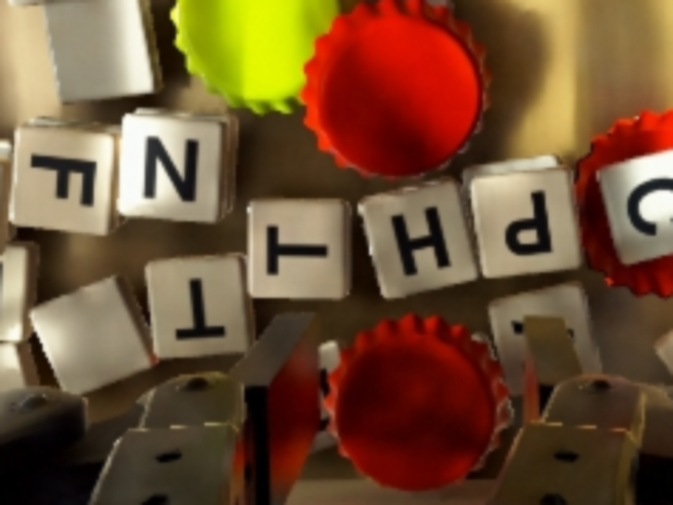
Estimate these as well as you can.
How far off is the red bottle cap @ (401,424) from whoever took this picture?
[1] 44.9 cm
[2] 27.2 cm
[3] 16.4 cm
3
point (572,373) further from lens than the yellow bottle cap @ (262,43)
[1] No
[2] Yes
1
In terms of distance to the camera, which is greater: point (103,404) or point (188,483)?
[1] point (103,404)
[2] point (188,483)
1
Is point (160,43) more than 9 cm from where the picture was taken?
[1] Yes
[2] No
1
